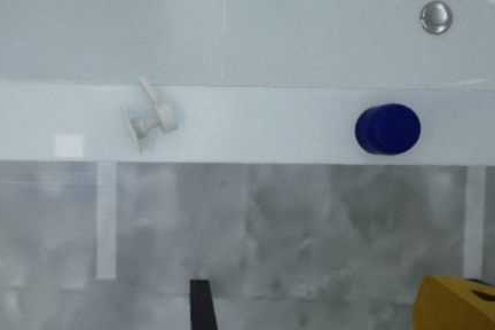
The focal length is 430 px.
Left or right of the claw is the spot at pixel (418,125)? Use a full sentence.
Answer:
Horizontally, the spot at pixel (418,125) is offset from the gripper to the right.
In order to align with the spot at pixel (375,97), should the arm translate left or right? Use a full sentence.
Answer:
Relative to the end effector, the spot at pixel (375,97) falls on the right.
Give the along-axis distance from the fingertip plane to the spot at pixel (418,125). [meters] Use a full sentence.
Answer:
In the pointing direction, the distance still to close between the jaws and the spot at pixel (418,125) is 0.249 m.
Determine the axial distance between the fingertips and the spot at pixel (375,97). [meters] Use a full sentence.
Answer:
The spot at pixel (375,97) lies ahead of the gripper tips, along the gripper axis, by 0.293 m.
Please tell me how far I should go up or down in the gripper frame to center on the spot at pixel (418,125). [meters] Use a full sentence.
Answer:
The gripper's vertical error to the spot at pixel (418,125), expressed in its own frame, is 0.076 m down.
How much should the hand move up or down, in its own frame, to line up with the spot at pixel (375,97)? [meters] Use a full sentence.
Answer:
In gripper coordinates, the vertical correction needed to align with the spot at pixel (375,97) is 0.069 m down.
